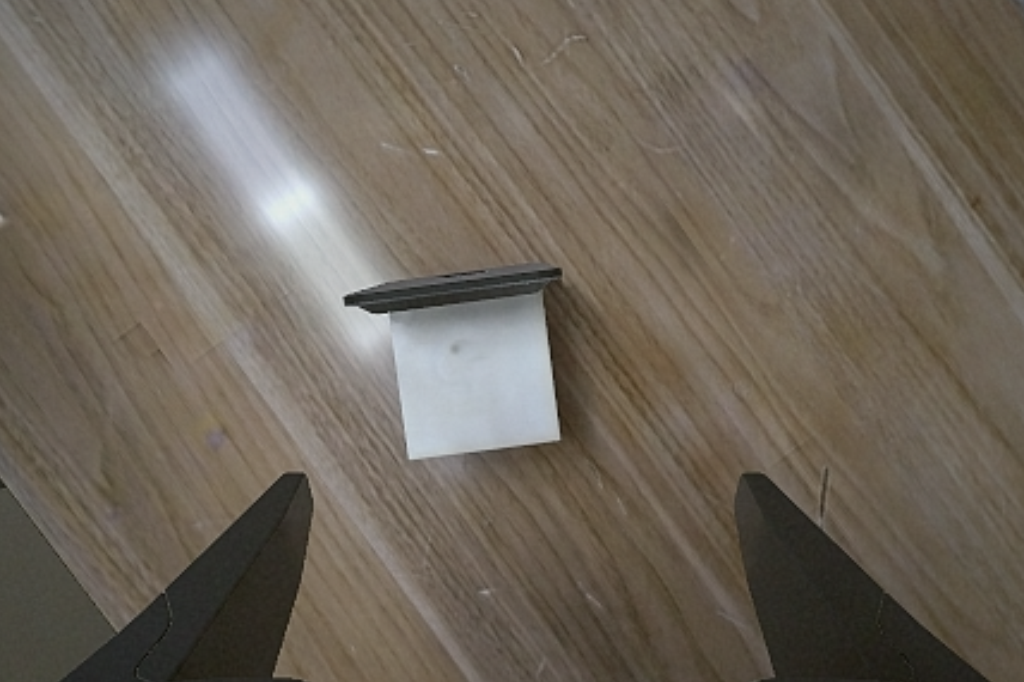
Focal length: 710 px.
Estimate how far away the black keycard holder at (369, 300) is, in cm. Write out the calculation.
Physical size ≈ 6.2 cm
Opposite edges: (344, 303), (561, 274)
Size in pixels = sqrt((561 - 344)^2 + (303 - 274)^2) = 219 px
Depth = focal length * physical size / size in pixels = 710 * 6.2 / 219 = 20.1 cm
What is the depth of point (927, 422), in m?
0.304
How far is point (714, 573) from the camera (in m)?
0.305
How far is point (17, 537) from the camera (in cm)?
115.8
